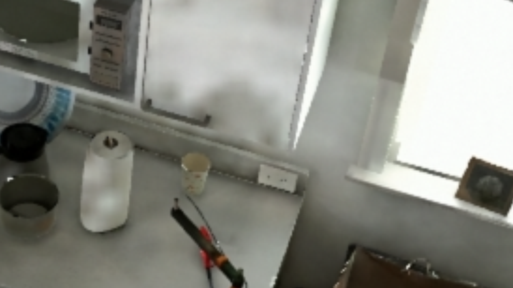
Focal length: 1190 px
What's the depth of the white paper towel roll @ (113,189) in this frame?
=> 3.29 m
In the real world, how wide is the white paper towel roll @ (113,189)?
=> 0.14 m
